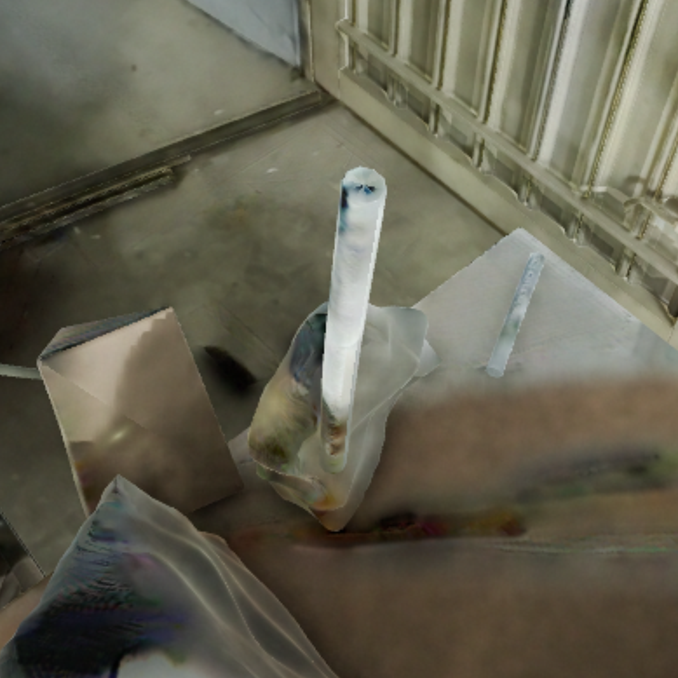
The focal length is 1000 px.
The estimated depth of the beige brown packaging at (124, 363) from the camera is 308 mm.
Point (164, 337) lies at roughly 317 mm from the camera.
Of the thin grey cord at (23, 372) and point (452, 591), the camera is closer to point (452, 591).
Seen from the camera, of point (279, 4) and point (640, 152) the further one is point (279, 4).
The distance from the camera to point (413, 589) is 383 mm.
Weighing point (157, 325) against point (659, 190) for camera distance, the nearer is point (157, 325).
